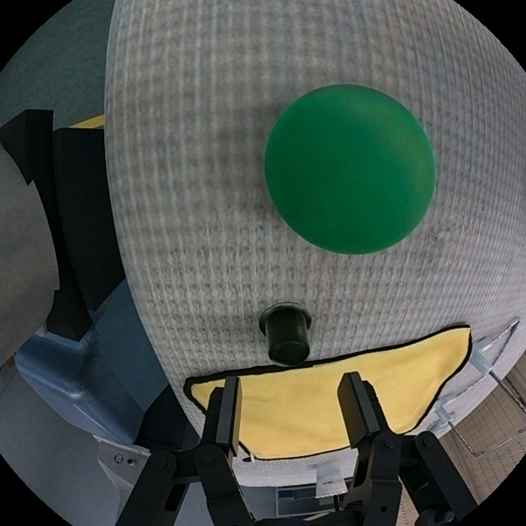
For a straight-on approach to the dark green cylinder, what lateral and vertical repositioning does the gripper need first? Answer in a sentence.
Lining up the fingers on the dark green cylinder means moving them 0.4 centimeters left and 1.9 centimeters up.
For a straight-on approach to the wire stand @ <480, 364>, what lateral and vertical repositioning does the gripper need first? Answer in a sentence.
Lining up the fingers on the wire stand @ <480, 364> means moving them 22.7 centimeters right and 6.2 centimeters down.
For a straight-on approach to point <173, 282>, what lateral and vertical repositioning does the gripper need first? Answer in a sentence.
Lining up the fingers on point <173, 282> means moving them 6.8 centimeters left and 3.9 centimeters up.
